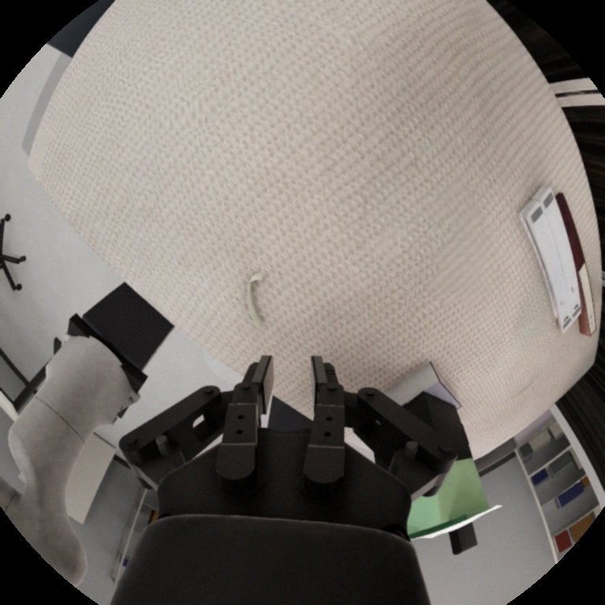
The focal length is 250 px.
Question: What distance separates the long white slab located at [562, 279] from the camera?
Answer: ~8.7 inches.

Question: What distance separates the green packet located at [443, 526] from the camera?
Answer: ~5.6 inches.

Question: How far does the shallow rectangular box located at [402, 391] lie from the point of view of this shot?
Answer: ~12.3 inches.

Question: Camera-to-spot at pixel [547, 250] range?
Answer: ~8.1 inches.

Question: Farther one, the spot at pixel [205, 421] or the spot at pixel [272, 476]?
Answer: The spot at pixel [205, 421].

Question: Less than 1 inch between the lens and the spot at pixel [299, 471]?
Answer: No.

